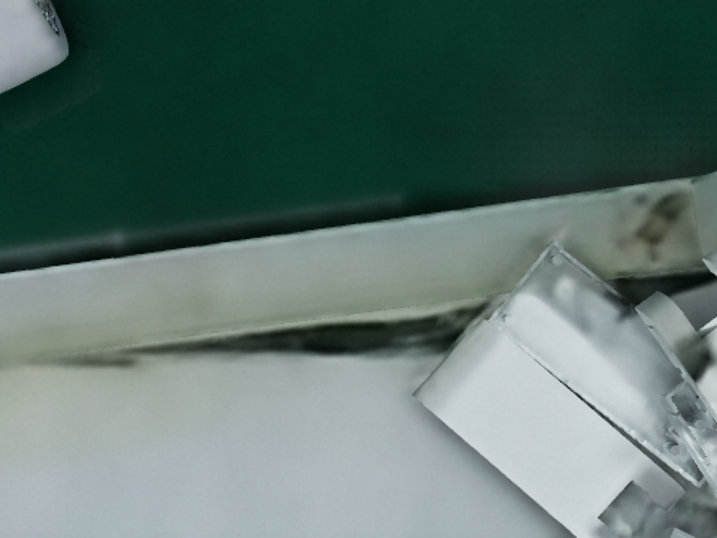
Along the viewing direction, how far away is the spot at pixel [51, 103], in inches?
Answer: Approximately 16.1 in
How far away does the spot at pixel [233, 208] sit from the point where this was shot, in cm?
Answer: Approximately 40.9 cm
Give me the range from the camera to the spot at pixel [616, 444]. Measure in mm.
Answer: Approximately 379 mm
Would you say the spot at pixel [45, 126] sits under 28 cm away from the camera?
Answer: No
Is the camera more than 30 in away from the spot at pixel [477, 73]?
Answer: No
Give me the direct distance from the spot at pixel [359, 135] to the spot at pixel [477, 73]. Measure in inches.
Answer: Approximately 2.2 in
